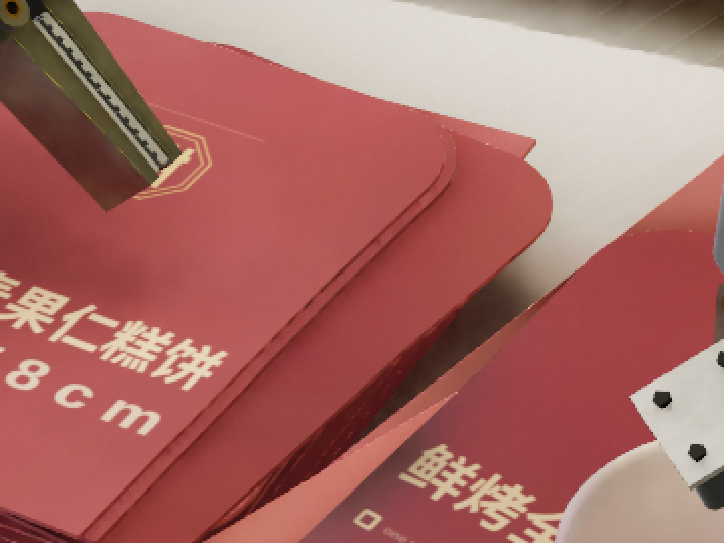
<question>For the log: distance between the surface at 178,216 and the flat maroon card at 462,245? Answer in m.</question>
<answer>0.08</answer>
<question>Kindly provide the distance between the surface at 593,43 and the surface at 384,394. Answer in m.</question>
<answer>0.17</answer>
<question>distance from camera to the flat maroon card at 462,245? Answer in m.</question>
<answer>1.37</answer>
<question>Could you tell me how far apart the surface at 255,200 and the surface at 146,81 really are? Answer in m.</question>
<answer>0.07</answer>
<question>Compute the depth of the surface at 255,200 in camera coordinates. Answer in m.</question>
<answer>1.39</answer>
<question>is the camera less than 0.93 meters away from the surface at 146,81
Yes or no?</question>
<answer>no</answer>
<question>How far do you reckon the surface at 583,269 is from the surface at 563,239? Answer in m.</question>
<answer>0.06</answer>
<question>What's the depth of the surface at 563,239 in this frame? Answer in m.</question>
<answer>1.43</answer>
